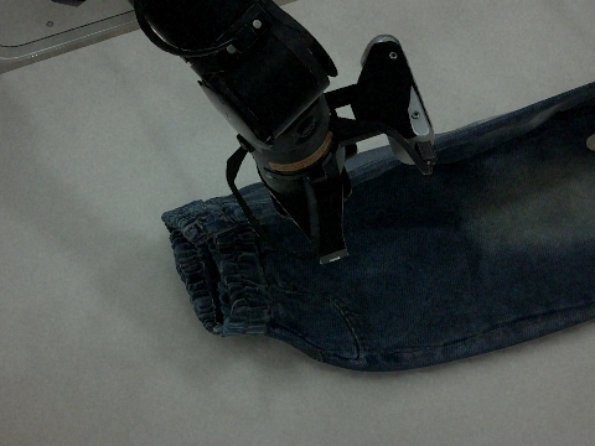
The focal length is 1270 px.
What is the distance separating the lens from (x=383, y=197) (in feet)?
3.714

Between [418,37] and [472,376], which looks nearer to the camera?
[472,376]

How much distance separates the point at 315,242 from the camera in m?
0.817

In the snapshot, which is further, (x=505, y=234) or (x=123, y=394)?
(x=505, y=234)

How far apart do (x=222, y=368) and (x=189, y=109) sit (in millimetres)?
246

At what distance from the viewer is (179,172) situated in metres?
1.144

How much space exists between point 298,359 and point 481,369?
0.161 m

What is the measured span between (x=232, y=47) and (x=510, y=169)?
51.4 centimetres

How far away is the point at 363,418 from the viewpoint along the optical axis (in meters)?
1.080

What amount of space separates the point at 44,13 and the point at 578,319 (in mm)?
787

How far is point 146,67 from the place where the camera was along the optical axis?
1.179 m

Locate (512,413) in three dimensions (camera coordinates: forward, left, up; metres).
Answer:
(1.096, -0.185, -0.164)

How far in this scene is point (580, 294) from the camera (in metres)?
1.127

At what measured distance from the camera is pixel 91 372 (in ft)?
3.506

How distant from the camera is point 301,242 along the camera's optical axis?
1096 mm

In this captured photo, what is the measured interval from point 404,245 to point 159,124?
249 mm

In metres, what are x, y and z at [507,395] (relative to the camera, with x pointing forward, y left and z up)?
(1.101, -0.182, -0.150)

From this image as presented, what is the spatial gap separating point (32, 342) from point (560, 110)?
1.730ft

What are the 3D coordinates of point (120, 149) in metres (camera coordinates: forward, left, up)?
(1.146, 0.159, 0.066)

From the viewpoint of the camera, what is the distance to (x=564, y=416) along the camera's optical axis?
1.099 m

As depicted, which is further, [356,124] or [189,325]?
[189,325]

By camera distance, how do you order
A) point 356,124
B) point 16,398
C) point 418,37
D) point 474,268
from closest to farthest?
point 356,124, point 16,398, point 474,268, point 418,37

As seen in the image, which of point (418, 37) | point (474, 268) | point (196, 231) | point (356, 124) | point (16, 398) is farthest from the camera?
point (418, 37)
